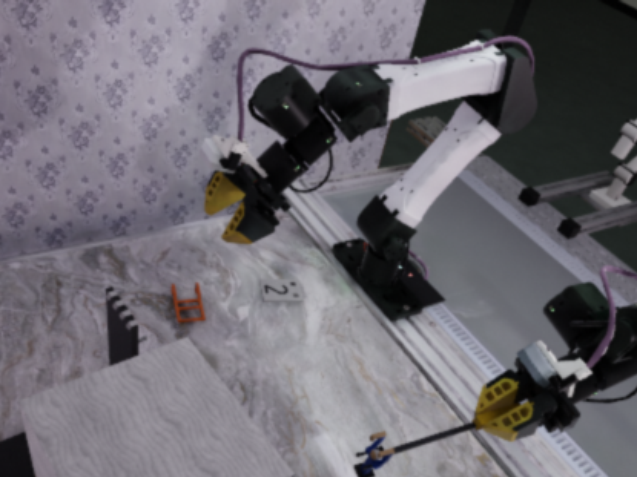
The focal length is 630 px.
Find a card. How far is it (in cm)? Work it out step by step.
Position in the image: (278, 293)
Edges: (260, 290), (300, 290)
Size in pixels = 300 - 260 = 40 px
True size ~ 6.7 cm
Distance = focal length * true size / size in pixels = 630 * 6.7 / 40 = 105.5 cm
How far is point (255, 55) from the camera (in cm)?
107.7
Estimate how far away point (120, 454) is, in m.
0.56
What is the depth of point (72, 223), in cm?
111.3
